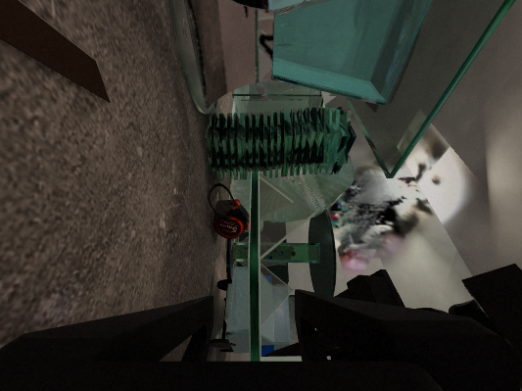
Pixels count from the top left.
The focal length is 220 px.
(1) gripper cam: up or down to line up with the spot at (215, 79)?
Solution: Up.
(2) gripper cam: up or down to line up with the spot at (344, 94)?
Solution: Up.
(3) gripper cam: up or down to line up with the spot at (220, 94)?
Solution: Up.
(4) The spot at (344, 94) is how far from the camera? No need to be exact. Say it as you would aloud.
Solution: Thirty-three centimetres.
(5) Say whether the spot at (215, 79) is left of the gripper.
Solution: Yes.
